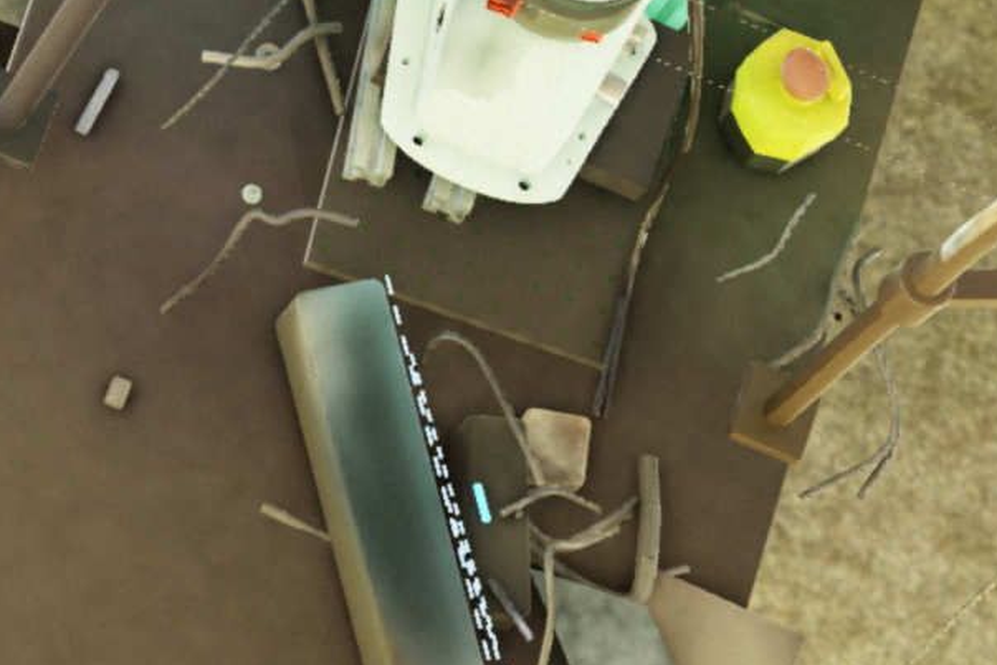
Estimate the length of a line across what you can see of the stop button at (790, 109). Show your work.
Physical size ≈ 8.6 cm
Endpoints: (752, 52), (817, 150)
Size in the image = √((817 - 752)² + (150 - 52)²) = 118 px
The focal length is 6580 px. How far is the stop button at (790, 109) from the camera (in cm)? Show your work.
Depth = focal length × physical size / size in the image = 6580 × 8.6 / 118 = 479.6 cm
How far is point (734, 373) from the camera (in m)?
4.629
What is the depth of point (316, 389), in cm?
447.6
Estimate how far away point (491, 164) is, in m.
4.545
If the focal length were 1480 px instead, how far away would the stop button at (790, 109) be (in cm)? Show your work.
Depth = focal length × physical size / size in the image = 1480 × 8.6 / 118 = 107.9 cm
